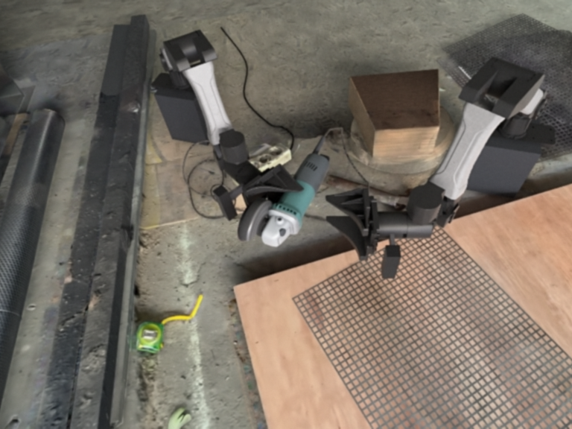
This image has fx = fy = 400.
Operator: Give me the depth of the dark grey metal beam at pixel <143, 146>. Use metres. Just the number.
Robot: 1.315
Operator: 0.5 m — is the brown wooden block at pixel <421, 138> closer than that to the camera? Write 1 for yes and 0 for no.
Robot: 0
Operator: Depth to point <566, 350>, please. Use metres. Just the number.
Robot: 0.822
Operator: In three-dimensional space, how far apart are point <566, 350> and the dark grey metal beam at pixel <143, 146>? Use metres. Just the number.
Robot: 1.266
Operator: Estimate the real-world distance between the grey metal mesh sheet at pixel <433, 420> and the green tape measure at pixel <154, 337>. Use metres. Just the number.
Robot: 0.620
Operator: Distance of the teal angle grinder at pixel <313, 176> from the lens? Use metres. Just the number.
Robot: 0.869
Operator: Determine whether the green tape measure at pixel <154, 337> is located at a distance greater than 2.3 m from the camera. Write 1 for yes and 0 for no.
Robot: 0
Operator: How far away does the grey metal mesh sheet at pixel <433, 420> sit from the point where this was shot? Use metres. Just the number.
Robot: 0.763
